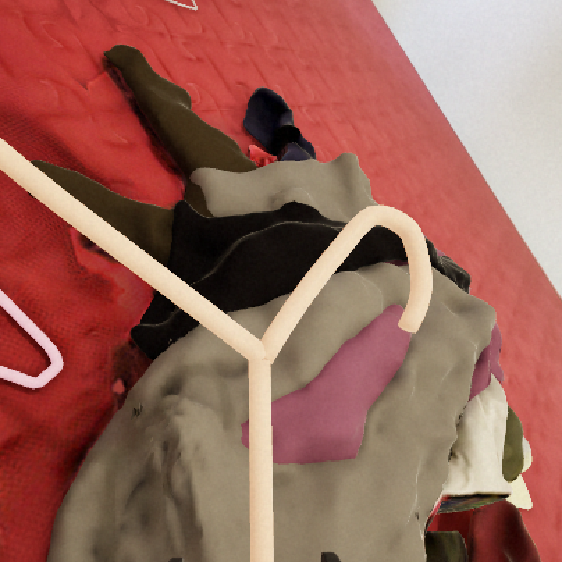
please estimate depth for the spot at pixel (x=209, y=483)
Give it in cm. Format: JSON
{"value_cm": 23.3}

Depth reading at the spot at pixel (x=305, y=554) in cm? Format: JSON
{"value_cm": 25.2}

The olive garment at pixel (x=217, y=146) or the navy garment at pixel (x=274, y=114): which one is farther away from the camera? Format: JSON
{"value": "navy garment"}

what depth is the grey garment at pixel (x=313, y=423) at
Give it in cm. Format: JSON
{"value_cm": 28.6}

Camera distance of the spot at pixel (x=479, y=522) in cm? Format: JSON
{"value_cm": 49.3}

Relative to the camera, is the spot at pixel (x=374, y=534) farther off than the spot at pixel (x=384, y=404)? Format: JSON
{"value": false}

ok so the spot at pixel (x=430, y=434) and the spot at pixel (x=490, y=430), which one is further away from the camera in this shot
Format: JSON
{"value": "spot at pixel (x=490, y=430)"}

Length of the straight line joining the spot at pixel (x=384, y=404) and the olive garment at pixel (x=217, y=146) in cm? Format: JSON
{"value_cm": 37.5}

